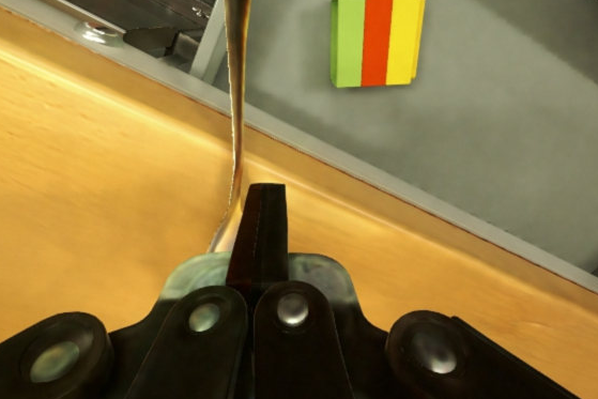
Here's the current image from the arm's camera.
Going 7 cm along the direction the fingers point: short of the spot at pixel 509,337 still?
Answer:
No.
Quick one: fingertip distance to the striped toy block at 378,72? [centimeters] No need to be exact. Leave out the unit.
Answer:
18
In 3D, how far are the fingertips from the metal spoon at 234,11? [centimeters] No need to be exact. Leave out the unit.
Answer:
8
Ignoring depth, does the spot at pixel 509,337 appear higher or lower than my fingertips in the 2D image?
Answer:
Lower.
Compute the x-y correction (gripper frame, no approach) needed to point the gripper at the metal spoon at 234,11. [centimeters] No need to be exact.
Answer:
left: 1, then up: 5
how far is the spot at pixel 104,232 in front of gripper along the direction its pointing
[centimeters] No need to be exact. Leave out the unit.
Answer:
3
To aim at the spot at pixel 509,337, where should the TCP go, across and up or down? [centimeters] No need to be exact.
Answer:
right: 13, then down: 11
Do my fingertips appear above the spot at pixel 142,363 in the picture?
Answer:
Yes.
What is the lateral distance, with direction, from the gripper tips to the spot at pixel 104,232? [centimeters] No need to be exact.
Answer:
left: 8
